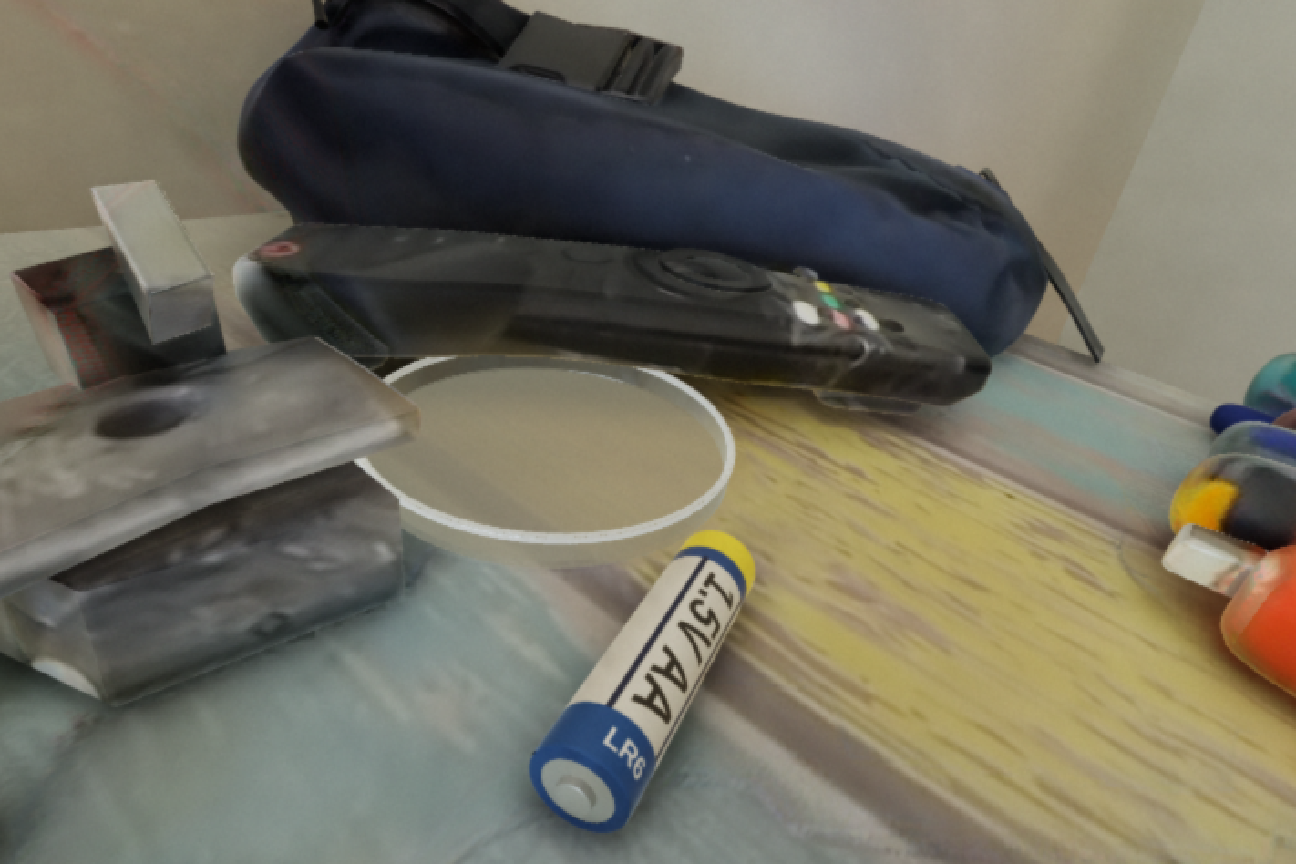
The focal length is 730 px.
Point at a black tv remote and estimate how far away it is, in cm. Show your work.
Position in the image: (516, 294)
Opposite edges: (233, 283), (980, 347)
Apparent size = √((980 - 233)² + (347 - 283)²) = 750 px
Physical size ≈ 17.4 cm
Depth = focal length × physical size / apparent size = 730 × 17.4 / 750 = 16.9 cm
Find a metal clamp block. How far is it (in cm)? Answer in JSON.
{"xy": [206, 494], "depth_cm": 8.9}
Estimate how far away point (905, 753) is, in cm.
10.9
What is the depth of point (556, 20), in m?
0.269
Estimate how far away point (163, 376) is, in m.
0.107
